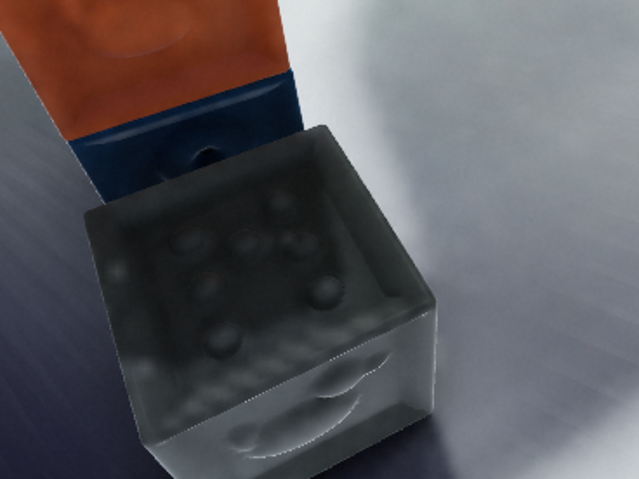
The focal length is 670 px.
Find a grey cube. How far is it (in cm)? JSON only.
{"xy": [303, 328], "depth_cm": 12.4}
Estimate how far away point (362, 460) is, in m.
0.158
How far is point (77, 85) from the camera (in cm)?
14.5
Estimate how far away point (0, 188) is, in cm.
21.2
